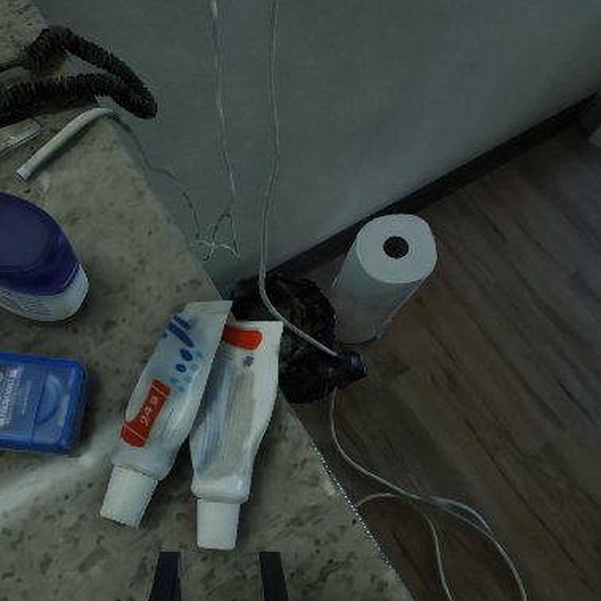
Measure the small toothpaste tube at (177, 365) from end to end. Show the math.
Physical size ~ 8.2 cm
Opposite edges: (139, 472), (201, 302)
Size in the image = sqrt((201 - 139)**2 + (472 - 302)**2) = 181 px
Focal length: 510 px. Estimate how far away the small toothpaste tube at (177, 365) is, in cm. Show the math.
Distance from the camera = focal length * physical size / size in the image = 510 * 8.2 / 181 = 23.1 cm
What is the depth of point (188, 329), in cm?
23.2
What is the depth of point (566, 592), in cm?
97.3
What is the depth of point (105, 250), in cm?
26.1
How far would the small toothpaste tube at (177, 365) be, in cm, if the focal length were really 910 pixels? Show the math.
Distance from the camera = focal length * physical size / size in the image = 910 * 8.2 / 181 = 41.2 cm
